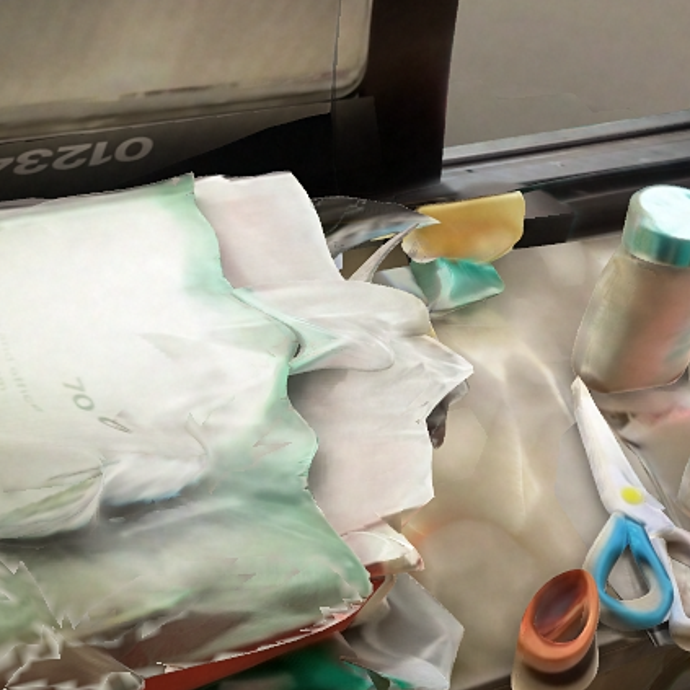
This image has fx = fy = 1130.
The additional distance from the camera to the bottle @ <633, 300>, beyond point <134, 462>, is 6.1 inches.
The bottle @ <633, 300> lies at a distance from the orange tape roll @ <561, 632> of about 6.3 inches.
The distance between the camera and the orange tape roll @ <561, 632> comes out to 17.1 inches.
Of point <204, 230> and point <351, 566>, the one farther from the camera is point <204, 230>.
